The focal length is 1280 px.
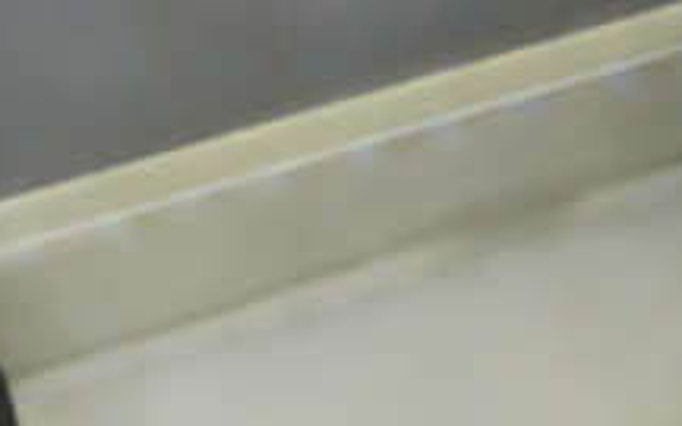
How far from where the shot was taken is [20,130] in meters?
0.25

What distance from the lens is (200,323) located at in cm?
30.9

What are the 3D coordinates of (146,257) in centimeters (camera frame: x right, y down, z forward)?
(-4.2, 1.0, 27.9)

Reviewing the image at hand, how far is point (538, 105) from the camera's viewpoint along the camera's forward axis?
0.937ft

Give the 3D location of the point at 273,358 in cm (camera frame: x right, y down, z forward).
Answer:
(-1.7, 3.7, 32.0)

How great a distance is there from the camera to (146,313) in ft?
0.97

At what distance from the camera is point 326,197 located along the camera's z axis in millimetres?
285

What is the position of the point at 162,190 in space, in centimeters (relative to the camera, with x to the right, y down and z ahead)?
(-3.7, -0.5, 26.9)

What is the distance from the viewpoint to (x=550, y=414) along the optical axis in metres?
0.31

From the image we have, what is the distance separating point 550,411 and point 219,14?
5.15 inches

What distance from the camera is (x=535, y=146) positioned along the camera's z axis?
29.9 cm

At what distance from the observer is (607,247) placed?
13.30 inches

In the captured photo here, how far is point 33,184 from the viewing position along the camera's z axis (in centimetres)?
26.7
